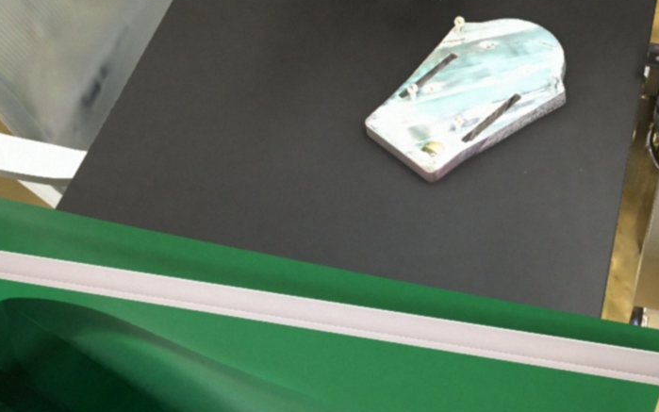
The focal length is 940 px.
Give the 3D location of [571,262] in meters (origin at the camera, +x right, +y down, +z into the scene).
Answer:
(0.276, 0.064, 1.058)

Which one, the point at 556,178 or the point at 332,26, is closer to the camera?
the point at 556,178

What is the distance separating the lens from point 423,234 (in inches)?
43.71

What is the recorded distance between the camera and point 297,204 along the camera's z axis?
3.817 feet

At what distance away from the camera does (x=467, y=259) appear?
1081mm

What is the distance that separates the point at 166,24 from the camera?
1.39 m

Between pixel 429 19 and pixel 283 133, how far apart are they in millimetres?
275

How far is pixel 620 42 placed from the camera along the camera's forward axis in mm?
1245

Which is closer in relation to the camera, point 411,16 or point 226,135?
point 226,135

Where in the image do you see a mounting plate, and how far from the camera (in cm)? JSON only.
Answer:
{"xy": [465, 75], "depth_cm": 122.0}

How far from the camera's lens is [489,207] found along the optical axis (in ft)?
3.67

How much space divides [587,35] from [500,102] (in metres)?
0.18

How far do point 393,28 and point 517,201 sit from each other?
343 mm

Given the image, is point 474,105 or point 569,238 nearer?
point 569,238

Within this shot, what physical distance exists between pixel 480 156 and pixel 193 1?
51.9 cm

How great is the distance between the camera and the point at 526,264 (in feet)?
3.50

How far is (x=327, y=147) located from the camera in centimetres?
121.0

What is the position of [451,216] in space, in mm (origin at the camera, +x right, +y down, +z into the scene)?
(145, 12, 1120)
